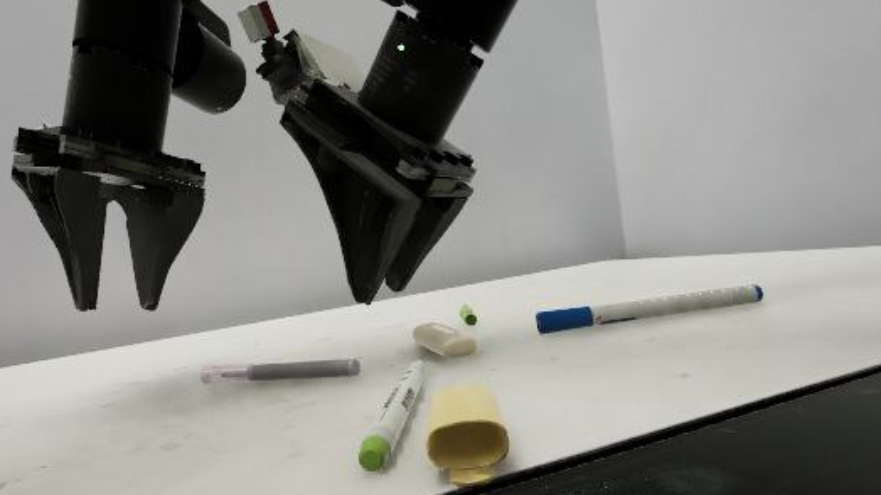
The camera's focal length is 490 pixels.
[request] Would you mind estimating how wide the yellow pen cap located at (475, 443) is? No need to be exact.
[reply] The yellow pen cap located at (475, 443): about 0.02 m.
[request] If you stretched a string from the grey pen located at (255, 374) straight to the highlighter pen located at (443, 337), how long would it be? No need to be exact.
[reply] About 0.13 m, straight-line.
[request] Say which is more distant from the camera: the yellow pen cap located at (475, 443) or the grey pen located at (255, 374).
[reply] The grey pen sits farther back.
